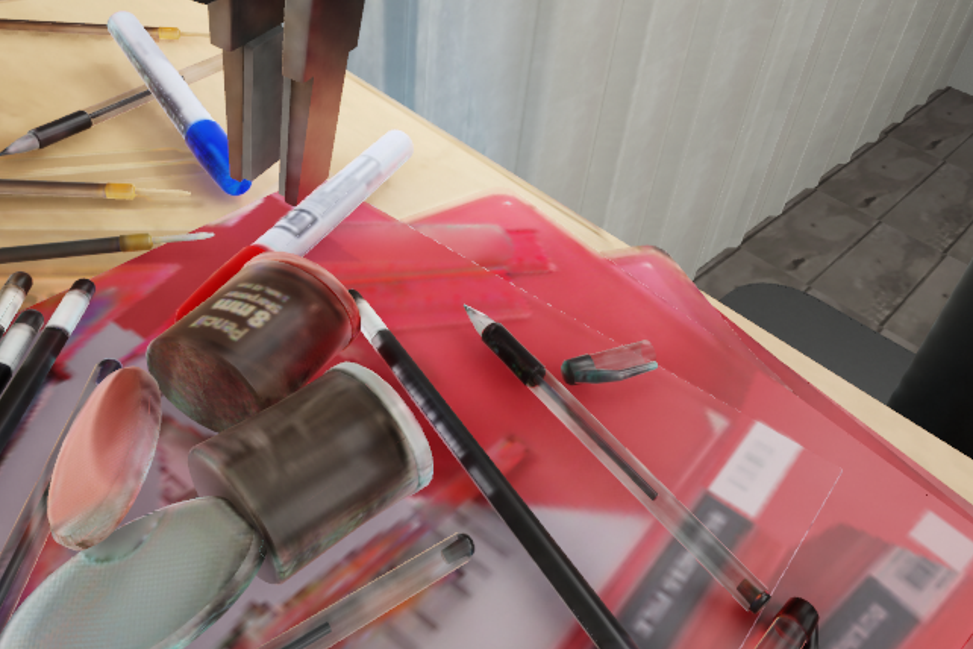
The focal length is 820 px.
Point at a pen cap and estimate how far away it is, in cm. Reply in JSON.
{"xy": [617, 358], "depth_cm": 26.2}
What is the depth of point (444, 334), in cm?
27.6
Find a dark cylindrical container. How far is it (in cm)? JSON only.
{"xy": [220, 367], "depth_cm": 21.0}
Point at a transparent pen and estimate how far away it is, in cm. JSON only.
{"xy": [312, 634], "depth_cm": 17.9}
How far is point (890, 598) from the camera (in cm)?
21.7
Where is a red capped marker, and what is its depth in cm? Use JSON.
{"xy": [373, 169], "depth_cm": 32.6}
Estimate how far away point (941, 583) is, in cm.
22.3
